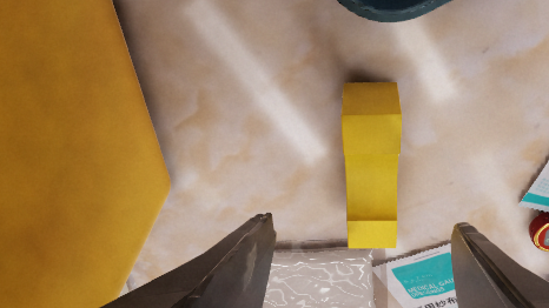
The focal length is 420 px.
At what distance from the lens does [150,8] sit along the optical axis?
0.173m

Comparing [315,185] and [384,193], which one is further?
[315,185]

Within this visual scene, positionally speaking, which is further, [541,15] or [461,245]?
[541,15]

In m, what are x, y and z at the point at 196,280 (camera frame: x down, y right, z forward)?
(0.028, -0.016, 0.098)

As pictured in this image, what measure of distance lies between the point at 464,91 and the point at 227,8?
0.339 feet

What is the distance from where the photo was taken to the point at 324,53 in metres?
0.171

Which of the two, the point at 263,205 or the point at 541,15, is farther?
the point at 263,205

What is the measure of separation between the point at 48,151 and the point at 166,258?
0.147 metres

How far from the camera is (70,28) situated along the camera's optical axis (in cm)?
14.6

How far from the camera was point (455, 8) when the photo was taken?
149mm

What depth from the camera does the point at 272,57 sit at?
176 millimetres

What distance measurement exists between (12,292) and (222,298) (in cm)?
6.0

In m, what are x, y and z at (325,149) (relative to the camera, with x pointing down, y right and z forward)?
(-0.002, 0.025, 0.201)

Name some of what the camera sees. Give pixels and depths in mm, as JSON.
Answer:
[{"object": "small red disc", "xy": [543, 235], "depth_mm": 200}, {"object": "yellow toy block", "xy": [369, 182], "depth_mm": 186}]

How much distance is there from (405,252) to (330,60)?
0.415 ft

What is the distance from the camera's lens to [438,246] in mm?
230

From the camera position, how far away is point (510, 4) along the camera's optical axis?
0.473ft

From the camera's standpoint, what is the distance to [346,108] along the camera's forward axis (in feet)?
0.523
